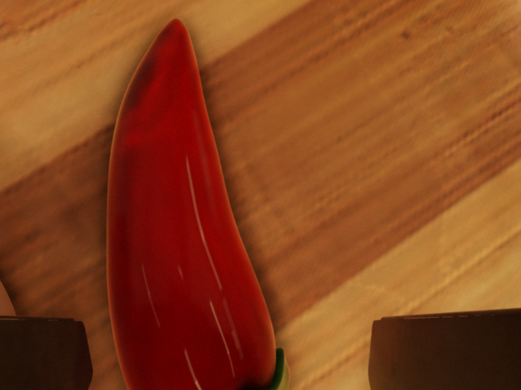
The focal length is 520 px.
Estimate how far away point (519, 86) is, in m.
0.123
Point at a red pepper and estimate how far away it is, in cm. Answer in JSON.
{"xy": [178, 378], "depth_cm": 8.2}
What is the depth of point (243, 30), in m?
0.125
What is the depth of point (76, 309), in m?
0.110
